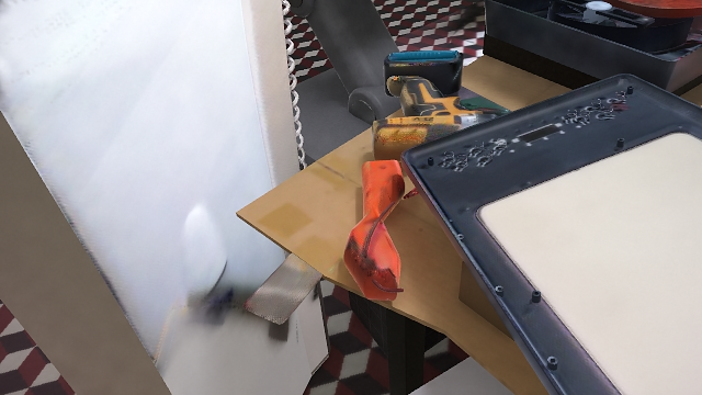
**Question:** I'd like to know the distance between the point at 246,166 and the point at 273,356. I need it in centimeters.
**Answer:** approx. 40 centimeters

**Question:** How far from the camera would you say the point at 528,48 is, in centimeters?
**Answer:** approx. 70 centimeters

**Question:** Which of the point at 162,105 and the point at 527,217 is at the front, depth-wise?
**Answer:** the point at 527,217

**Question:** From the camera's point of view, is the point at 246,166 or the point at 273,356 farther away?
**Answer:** the point at 273,356

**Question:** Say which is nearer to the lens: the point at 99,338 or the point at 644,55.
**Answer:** the point at 644,55

